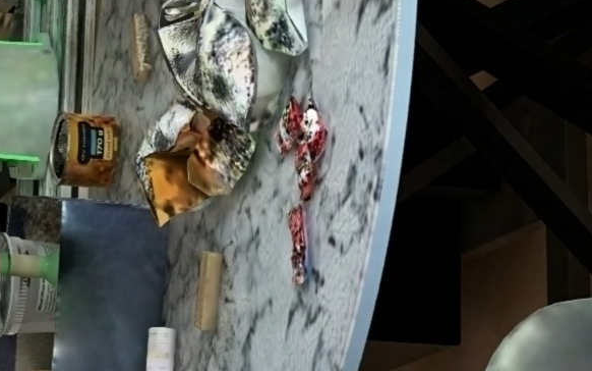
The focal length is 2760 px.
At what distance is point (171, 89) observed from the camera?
2.956 meters

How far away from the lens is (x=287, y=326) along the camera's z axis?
2513mm

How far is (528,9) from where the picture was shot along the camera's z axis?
2902 mm

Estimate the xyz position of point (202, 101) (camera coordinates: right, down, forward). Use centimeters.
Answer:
(-9.0, -8.1, 265.9)

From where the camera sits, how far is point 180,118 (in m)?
2.686

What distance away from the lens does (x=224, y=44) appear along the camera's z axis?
258.5cm

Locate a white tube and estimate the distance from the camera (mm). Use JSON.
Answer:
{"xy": [163, 367], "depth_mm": 2841}

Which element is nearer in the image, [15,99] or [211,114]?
[211,114]

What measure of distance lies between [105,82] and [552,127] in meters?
0.659

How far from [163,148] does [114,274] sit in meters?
0.237

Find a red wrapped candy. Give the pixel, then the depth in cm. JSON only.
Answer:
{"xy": [281, 137], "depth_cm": 255.0}

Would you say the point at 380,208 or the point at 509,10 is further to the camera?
the point at 509,10

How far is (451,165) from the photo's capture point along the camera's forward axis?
2919mm

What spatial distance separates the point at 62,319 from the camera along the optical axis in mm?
2879

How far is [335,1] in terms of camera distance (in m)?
2.455

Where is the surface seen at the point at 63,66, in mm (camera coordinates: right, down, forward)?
(-286, -146, 3406)

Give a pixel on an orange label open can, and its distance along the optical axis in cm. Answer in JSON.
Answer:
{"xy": [79, 150], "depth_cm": 312.7}

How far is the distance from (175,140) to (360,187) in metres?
0.375

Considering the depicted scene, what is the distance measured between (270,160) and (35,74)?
0.868m

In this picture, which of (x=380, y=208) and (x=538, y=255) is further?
(x=538, y=255)
